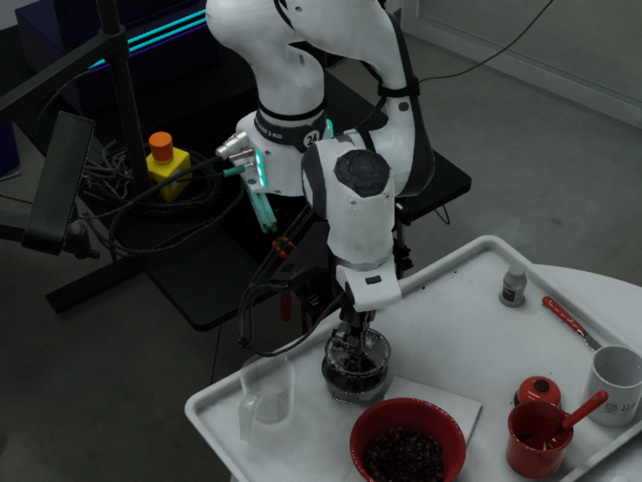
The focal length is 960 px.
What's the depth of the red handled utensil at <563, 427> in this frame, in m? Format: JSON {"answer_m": 1.35}
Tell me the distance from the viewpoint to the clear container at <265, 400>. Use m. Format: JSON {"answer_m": 1.40}
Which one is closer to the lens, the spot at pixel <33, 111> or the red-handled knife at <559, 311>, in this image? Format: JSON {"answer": "red-handled knife at <559, 311>"}
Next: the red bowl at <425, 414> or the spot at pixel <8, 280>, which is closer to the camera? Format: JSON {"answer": "red bowl at <425, 414>"}
